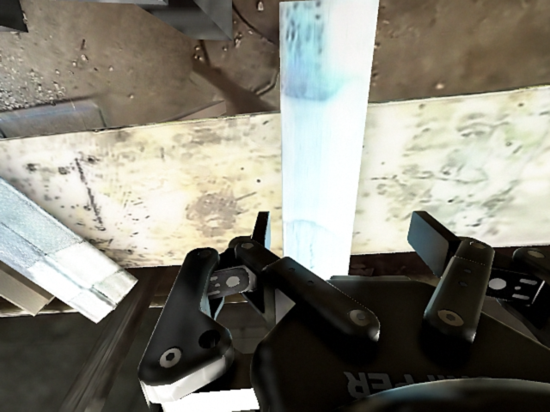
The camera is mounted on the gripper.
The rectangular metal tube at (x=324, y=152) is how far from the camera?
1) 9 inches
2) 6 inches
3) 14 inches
1
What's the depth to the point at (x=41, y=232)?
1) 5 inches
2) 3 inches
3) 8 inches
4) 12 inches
4
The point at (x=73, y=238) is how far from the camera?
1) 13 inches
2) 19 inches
1
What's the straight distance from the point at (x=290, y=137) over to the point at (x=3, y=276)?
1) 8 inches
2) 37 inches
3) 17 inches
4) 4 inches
3
